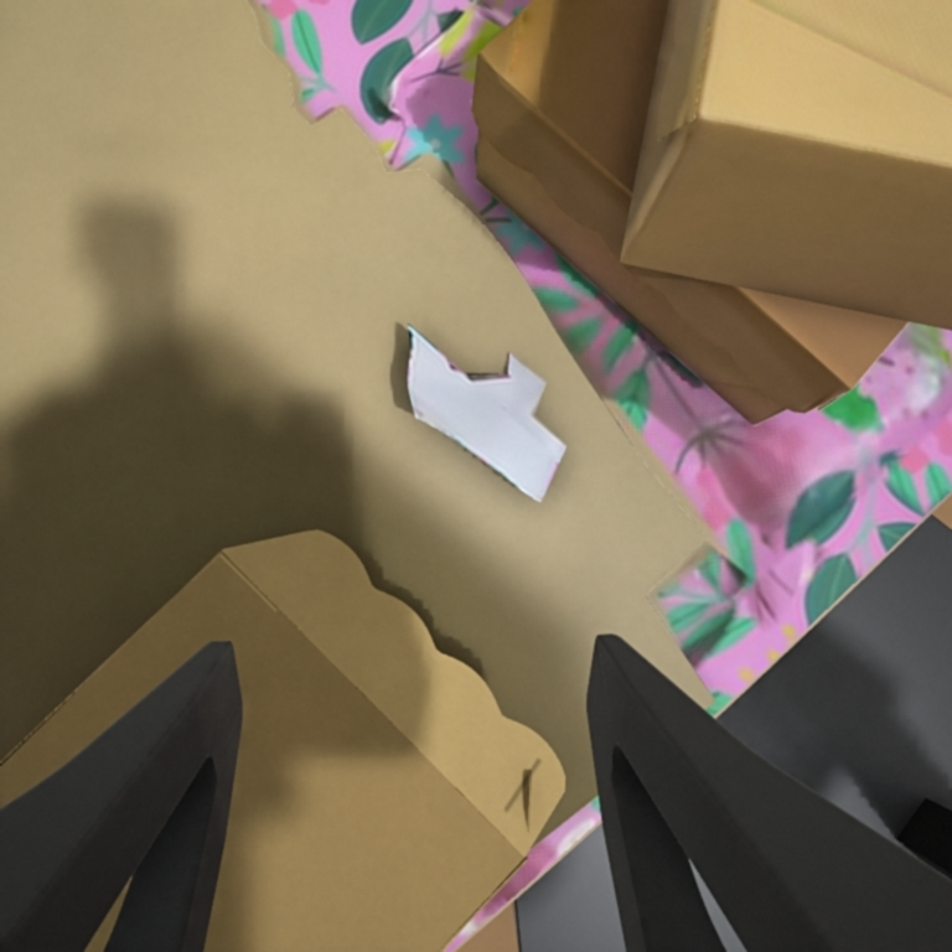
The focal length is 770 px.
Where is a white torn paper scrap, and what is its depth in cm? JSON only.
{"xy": [461, 412], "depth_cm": 26.3}
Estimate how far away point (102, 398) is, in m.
0.28
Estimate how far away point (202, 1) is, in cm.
30.1
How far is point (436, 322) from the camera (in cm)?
28.6
